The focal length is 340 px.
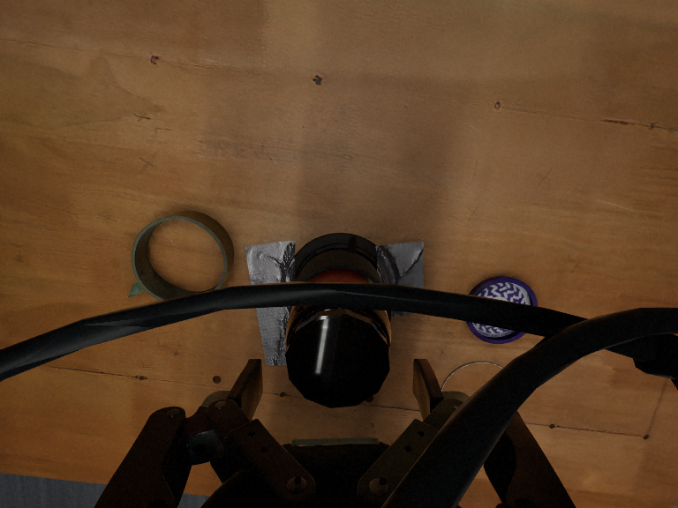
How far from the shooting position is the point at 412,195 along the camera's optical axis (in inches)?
11.99

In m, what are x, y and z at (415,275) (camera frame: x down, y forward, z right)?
(0.021, 0.321, 0.073)

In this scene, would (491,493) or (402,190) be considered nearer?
(402,190)

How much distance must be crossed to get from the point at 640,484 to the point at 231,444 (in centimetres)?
48.6

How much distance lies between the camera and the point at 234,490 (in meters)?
0.103

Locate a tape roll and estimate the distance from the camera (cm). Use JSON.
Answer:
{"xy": [154, 280], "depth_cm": 31.1}

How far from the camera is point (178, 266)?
322 millimetres

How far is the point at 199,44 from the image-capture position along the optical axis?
10.98 inches

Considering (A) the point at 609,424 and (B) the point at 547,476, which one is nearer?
(B) the point at 547,476

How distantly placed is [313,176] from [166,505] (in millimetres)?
250

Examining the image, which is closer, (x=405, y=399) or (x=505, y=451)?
(x=505, y=451)

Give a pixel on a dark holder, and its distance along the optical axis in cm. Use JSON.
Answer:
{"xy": [342, 257], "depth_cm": 27.4}

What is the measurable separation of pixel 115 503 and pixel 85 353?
12.30 inches

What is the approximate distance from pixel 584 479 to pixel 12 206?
64.5 centimetres

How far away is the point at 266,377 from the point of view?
34.8 centimetres

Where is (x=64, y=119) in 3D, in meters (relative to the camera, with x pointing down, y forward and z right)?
(-0.117, 0.293, -0.239)

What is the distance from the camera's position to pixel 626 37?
274mm

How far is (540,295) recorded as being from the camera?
0.325m

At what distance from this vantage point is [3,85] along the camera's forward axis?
0.288 metres
